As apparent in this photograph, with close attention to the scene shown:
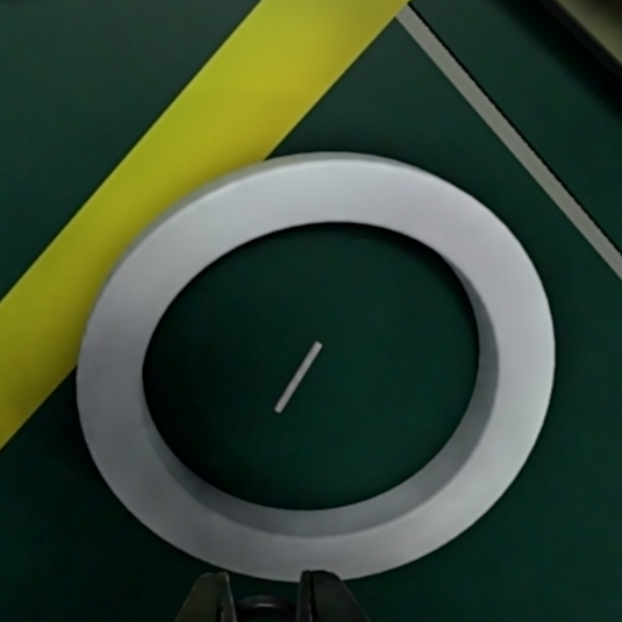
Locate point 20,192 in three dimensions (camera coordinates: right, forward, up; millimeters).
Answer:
(-60, 165, 24)

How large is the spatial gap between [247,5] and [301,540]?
0.12 metres

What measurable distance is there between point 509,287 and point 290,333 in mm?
49

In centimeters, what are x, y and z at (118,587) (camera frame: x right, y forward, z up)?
(-4.8, 19.9, -6.9)

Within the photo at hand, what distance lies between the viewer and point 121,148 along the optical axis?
0.542ft

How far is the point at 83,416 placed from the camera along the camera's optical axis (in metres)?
0.17

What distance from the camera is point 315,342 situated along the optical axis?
18.5cm

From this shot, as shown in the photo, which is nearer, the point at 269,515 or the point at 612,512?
the point at 269,515

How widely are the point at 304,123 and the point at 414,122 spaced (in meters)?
0.02

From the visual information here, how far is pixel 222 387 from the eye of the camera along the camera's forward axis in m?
0.19

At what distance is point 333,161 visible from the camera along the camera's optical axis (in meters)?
0.16

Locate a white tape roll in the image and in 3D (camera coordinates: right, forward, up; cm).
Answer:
(235,528), at (-1.7, 18.4, -5.0)

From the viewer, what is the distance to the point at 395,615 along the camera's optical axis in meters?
0.21

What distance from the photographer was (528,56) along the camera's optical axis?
17.3 centimetres

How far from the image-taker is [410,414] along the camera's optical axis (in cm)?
19.7

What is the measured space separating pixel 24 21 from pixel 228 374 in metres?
0.09

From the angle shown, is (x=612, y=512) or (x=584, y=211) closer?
(x=584, y=211)

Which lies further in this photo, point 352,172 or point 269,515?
point 269,515
